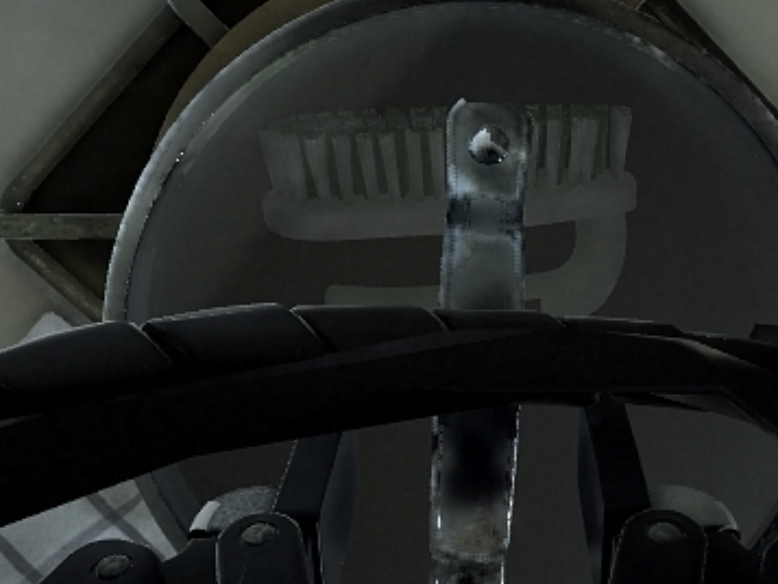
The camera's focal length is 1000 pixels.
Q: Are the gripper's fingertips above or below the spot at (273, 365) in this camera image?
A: below
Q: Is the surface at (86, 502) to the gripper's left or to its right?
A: left
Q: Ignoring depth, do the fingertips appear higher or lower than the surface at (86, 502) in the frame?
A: higher
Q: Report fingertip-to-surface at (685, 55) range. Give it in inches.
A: 3.5
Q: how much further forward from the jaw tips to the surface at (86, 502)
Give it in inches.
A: 5.5
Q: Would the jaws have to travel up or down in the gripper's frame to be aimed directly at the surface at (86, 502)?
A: down
